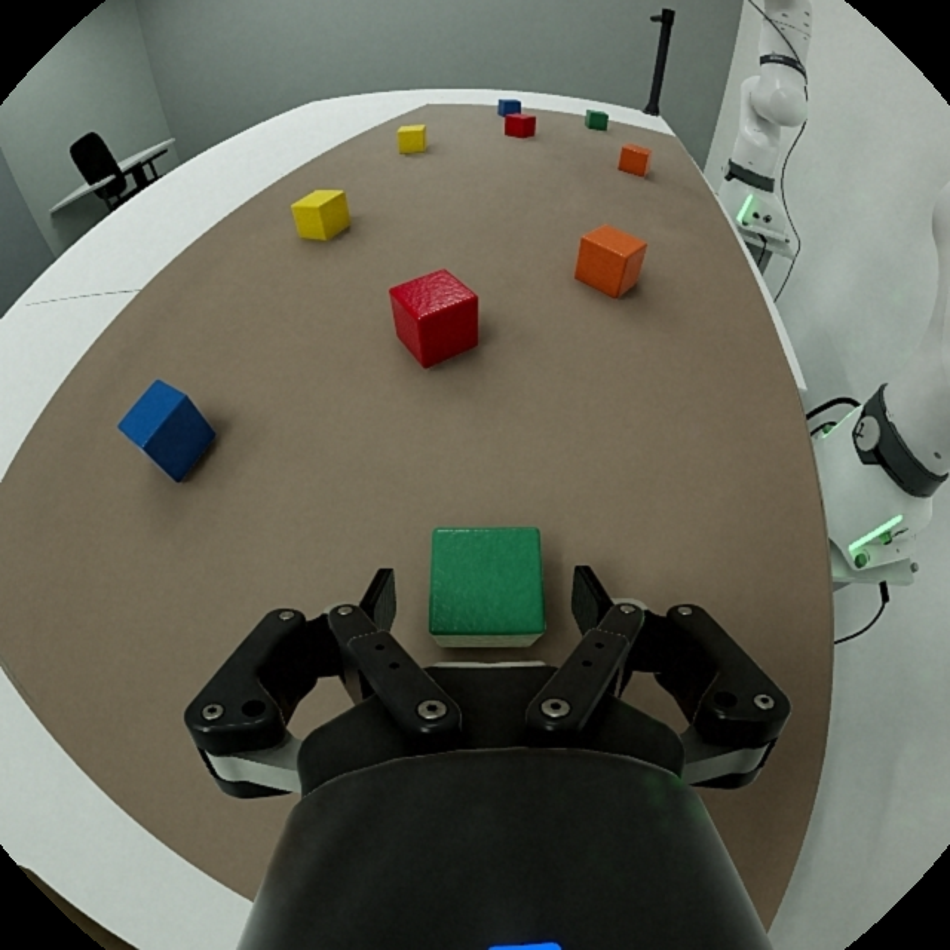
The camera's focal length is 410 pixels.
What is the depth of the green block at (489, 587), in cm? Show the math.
Actual span ≈ 4.8 cm
Edges: (430, 587), (542, 587)
Apparent span = 542 - 430 = 112 px
Depth = focal length × actual span / apparent span = 410 × 4.8 / 112 = 17.6 cm
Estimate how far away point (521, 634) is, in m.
0.16
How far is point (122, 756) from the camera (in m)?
0.15
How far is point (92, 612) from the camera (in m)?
0.20
